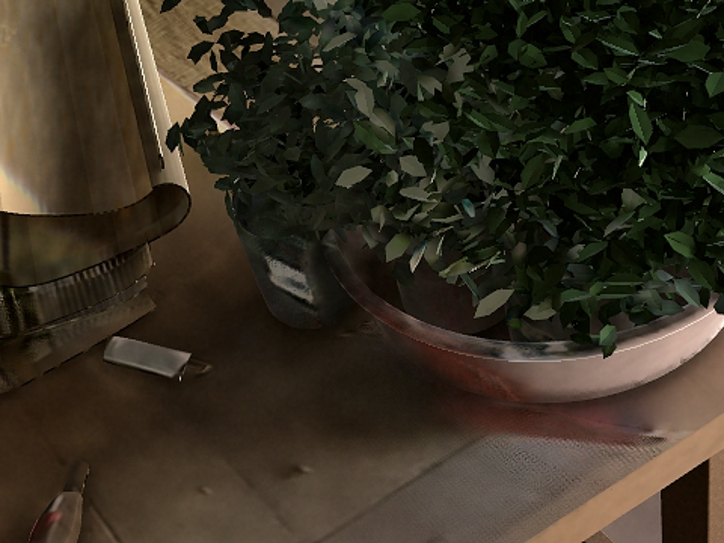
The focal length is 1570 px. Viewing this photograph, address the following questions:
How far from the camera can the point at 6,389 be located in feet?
4.250

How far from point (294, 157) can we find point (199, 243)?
0.249 metres

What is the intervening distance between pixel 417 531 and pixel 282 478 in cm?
11.7

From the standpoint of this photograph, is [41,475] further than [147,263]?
No

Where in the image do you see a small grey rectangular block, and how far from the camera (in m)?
(141,356), 1.294 m

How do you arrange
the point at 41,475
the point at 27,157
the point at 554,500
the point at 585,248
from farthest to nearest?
the point at 27,157
the point at 41,475
the point at 554,500
the point at 585,248

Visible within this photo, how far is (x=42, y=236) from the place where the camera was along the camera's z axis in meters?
1.413

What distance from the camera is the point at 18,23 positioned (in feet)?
5.193

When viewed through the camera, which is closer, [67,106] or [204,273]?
[204,273]

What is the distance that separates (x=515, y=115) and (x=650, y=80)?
11.8 centimetres

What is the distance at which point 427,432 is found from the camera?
120.6cm

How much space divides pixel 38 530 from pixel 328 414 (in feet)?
0.782

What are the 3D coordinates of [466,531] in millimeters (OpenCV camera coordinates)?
(75, 187, 1134)

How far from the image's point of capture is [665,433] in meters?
1.173

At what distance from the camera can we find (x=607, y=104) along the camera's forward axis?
3.434 feet

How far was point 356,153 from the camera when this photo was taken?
1200mm

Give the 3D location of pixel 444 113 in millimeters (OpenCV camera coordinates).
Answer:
(51, -97, 969)

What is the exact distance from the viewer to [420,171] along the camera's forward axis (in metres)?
0.969
